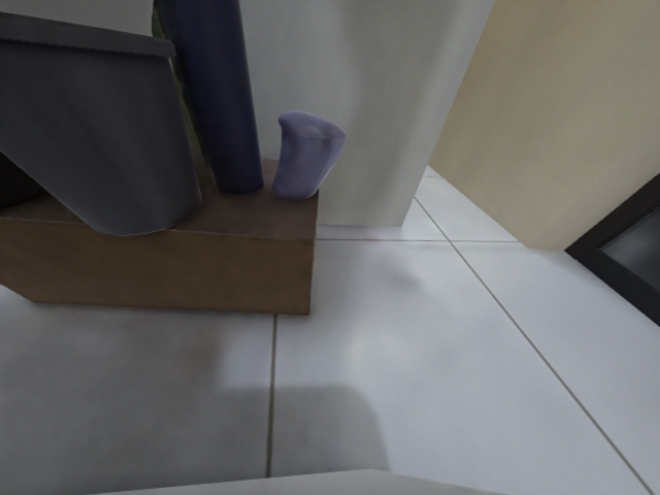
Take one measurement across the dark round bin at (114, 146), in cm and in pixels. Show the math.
True span ≈ 16.9 cm
Opposite edges: (101, 28), (101, 232)
Span in pixels = 232 − 28 = 204 px
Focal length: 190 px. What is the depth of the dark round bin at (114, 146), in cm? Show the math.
Depth = focal length × true span ÷ span in pixels = 190 × 16.9 ÷ 204 = 15.7 cm
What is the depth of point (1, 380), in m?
0.255
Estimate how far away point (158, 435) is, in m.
0.232
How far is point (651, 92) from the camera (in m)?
0.386
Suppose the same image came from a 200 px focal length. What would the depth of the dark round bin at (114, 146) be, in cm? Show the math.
Depth = focal length × true span ÷ span in pixels = 200 × 16.9 ÷ 204 = 16.6 cm
